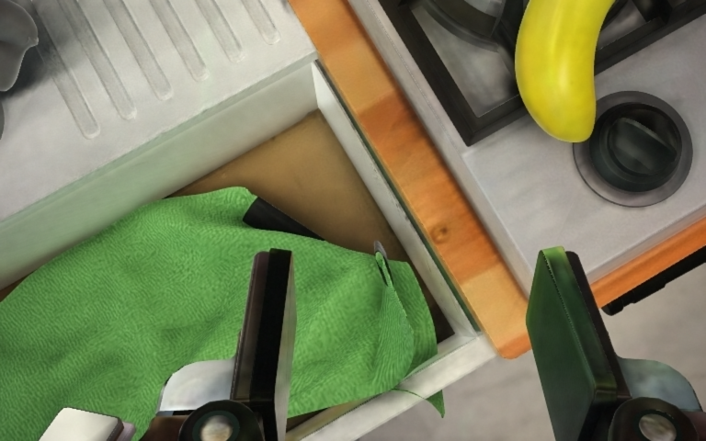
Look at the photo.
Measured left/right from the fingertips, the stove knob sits 10 centimeters to the right.
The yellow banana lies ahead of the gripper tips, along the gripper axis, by 12 centimeters.
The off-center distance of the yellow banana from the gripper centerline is 6 centimeters to the right.
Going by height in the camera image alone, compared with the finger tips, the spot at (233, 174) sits higher.
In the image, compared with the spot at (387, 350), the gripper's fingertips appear higher.
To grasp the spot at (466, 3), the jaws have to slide right.
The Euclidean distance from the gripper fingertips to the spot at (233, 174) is 28 centimeters.
